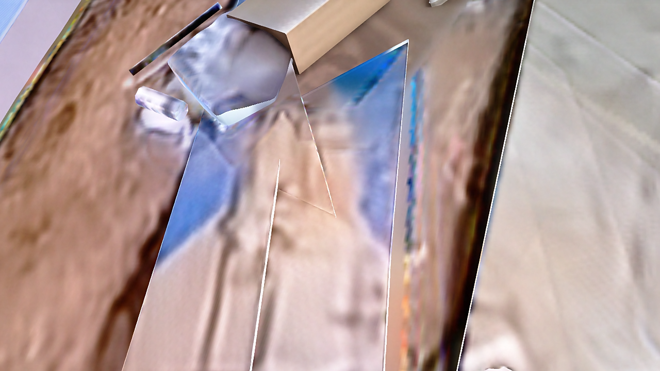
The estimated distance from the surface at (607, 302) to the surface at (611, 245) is 3.7cm.
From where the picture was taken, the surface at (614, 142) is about 50.9cm away.
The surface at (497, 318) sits 45.1cm from the camera.
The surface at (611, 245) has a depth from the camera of 46.4cm.
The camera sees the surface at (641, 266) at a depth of 45.2cm.
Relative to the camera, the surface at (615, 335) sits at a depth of 43.0cm.
